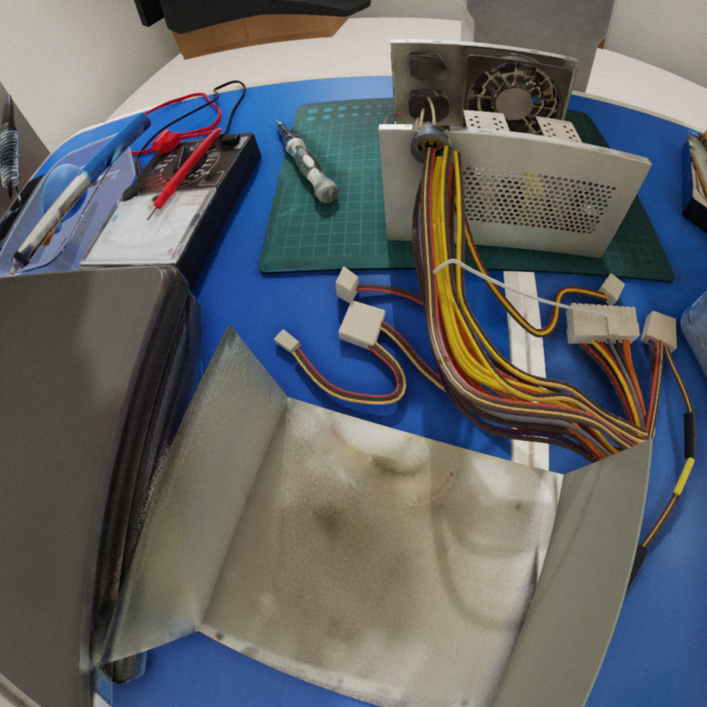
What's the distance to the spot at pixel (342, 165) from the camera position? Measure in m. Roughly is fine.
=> 0.28 m
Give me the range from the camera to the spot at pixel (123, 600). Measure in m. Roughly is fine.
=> 0.10 m
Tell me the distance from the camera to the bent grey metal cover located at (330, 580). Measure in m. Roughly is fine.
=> 0.16 m
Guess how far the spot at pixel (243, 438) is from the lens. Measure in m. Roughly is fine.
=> 0.16 m
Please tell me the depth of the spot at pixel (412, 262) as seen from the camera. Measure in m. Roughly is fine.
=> 0.23 m
